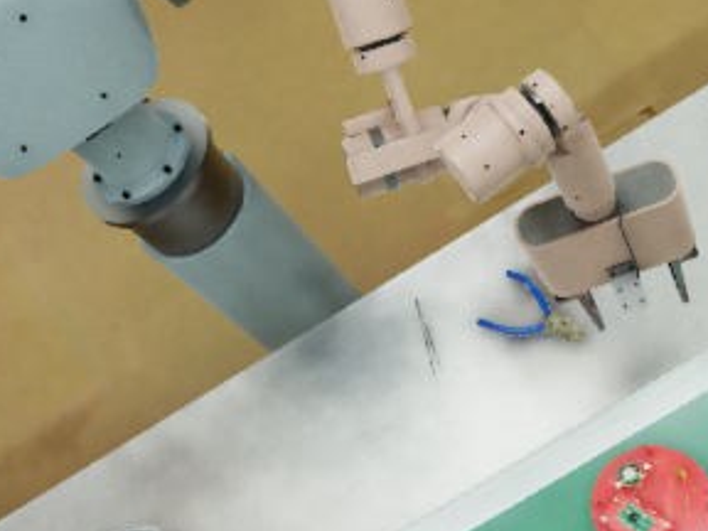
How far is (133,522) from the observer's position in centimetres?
130.2

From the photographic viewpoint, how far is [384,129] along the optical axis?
106.8 centimetres

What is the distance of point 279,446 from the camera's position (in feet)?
4.155

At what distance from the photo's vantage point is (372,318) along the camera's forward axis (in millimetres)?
1296

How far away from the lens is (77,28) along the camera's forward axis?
1.038m

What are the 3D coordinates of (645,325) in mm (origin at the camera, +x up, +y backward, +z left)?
(-67, -1143, -326)

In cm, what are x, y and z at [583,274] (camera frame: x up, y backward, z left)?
(-0.8, -96.1, -21.6)

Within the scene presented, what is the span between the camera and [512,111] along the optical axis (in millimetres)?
786

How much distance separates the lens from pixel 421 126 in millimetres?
1059

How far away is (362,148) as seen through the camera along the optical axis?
1.061 meters

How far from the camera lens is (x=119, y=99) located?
1124 mm

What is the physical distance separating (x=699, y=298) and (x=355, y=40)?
47.2 centimetres

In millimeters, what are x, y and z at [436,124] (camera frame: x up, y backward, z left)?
(145, -1058, -85)

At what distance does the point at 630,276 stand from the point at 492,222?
13.56 inches
